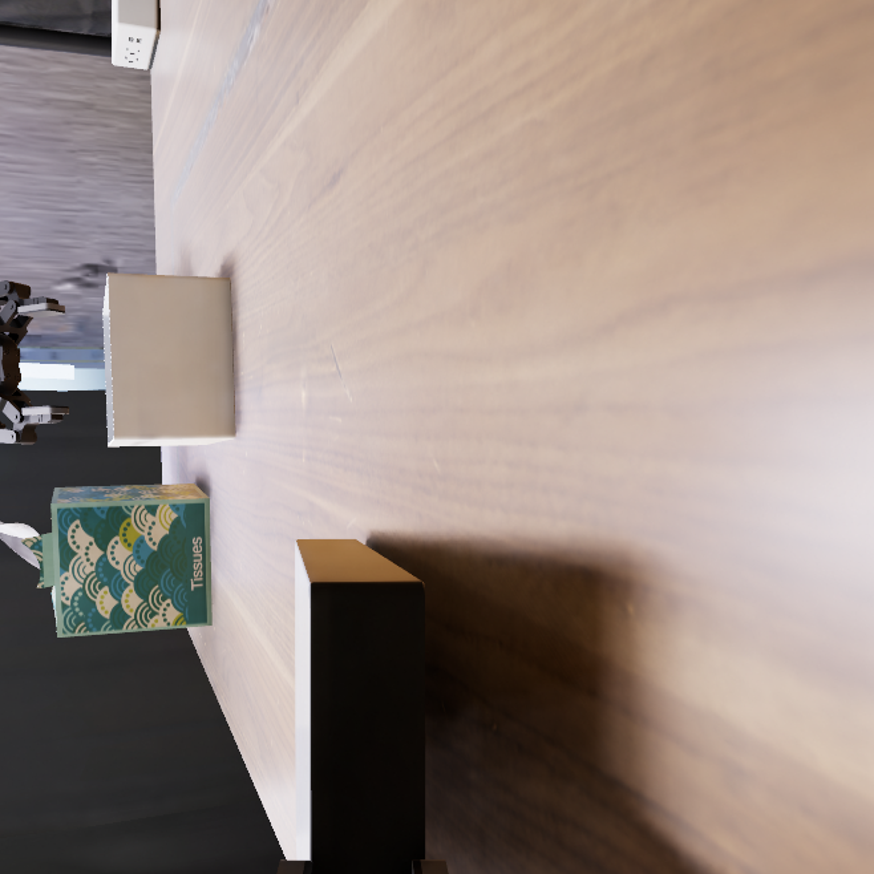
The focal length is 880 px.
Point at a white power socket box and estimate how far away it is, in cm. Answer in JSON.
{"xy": [129, 41], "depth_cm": 101.9}
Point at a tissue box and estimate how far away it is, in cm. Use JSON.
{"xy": [85, 558], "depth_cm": 72.3}
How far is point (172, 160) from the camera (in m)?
0.932
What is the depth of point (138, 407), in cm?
58.7
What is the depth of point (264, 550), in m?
0.527
